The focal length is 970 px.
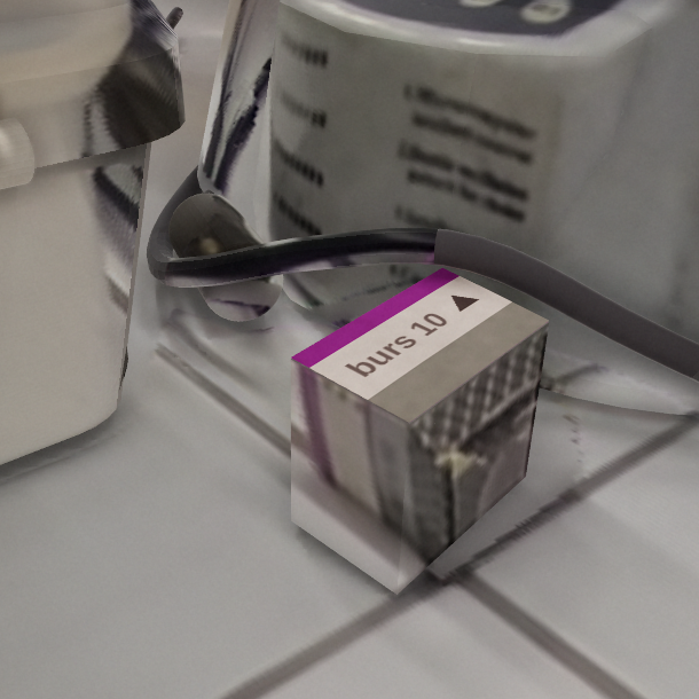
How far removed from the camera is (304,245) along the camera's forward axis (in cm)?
18.9

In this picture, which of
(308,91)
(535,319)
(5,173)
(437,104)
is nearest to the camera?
(5,173)

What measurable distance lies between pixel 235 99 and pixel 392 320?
0.127 meters

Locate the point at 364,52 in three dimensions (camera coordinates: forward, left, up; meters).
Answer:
(0.197, -0.003, 0.060)

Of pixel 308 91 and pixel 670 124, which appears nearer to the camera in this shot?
pixel 670 124

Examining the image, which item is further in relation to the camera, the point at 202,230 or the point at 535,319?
the point at 202,230

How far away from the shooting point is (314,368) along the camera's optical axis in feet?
0.506

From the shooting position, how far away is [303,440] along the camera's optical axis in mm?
162

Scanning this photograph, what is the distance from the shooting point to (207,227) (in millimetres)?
237

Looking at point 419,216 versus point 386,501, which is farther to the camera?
point 419,216

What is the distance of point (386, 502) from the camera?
152mm

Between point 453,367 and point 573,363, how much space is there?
6.0cm

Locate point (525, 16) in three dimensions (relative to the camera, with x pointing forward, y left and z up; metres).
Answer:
(0.190, -0.034, 0.064)

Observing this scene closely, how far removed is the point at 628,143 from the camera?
0.628ft

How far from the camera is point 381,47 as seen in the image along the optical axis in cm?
19.4

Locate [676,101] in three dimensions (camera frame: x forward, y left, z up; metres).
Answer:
(0.187, -0.062, 0.047)

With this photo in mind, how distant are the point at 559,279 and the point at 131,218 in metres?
0.079

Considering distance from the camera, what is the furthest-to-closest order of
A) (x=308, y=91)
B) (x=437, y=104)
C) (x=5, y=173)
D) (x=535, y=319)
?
(x=308, y=91)
(x=437, y=104)
(x=535, y=319)
(x=5, y=173)

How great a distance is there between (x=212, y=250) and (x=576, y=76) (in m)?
0.091

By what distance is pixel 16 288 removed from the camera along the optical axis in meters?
0.162

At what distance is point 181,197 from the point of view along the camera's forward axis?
0.292 metres

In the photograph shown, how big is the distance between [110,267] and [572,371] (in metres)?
0.098

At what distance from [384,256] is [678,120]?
0.204 ft
